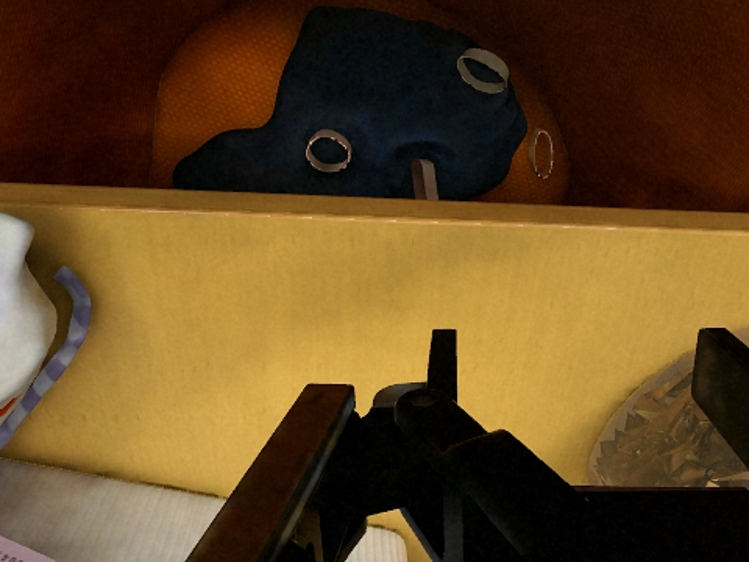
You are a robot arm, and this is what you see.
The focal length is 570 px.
How should I move — left/right, up/down — so the gripper aims at point (418, 78)?
Answer:
Just 3 inches left and 3 inches up.
Where is point (85, 311) left-right relative to the gripper fingers, and how far?
Answer:
My estimate is 9 inches left.
How close are the fingertips to point (565, 430), distance-wise?
Answer:
That's about 10 inches.
Advance the TCP 10 inches along its approach direction: would it remain short of point (418, 78)? Write 1 for yes and 0 for no.
Answer:
1
